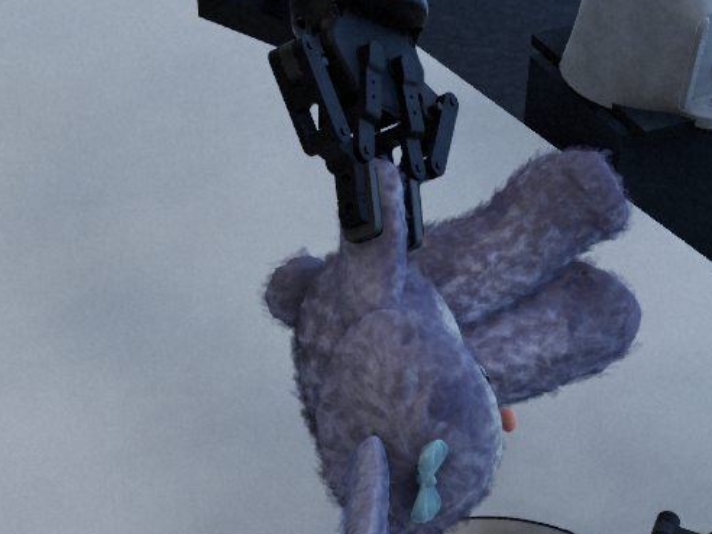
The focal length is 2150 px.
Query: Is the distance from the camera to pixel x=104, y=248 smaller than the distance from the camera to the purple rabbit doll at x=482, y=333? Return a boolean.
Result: false
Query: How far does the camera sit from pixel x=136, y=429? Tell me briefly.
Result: Pixel x=136, y=429 is at a depth of 1.33 meters.
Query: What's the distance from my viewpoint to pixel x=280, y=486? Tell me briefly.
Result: The camera is separated from pixel x=280, y=486 by 1.29 meters.
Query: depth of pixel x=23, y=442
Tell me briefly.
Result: Pixel x=23, y=442 sits 1.32 meters from the camera.
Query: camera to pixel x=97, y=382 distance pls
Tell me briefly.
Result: The range from the camera to pixel x=97, y=382 is 1.37 meters.
